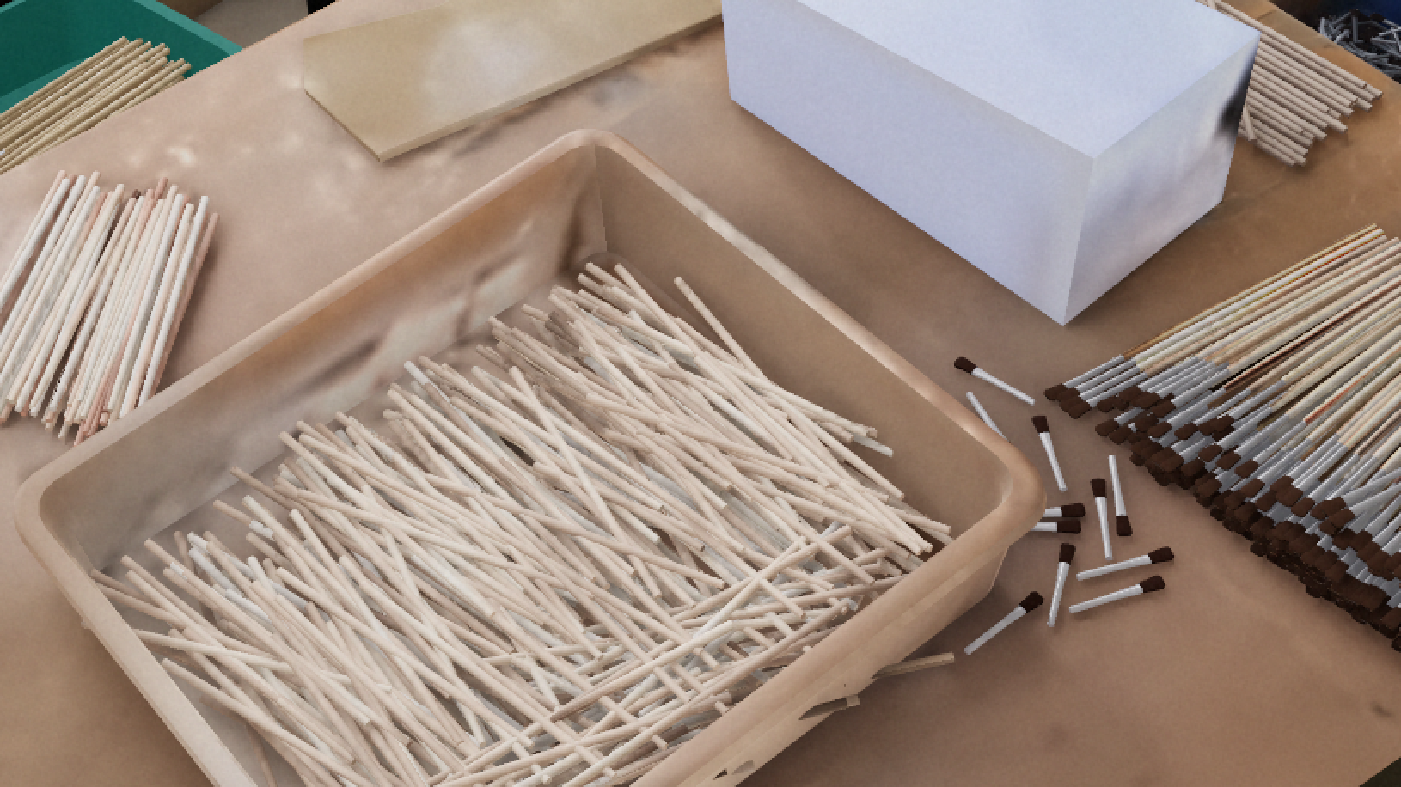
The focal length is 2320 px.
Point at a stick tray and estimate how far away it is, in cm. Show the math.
Pixel: (697, 511)
Opposite edges: (199, 766), (857, 322)
Span in pixels = √((857 − 199)² + (766 − 322)²) = 794 px
Physical span ≈ 32.4 cm
Distance = focal length × physical span ÷ span in pixels = 2320 × 32.4 ÷ 794 = 94.7 cm
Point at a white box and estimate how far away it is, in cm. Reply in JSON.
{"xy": [1039, 48], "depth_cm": 103.7}
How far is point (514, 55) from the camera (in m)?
1.214
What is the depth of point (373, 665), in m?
0.924
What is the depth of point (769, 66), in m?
1.135
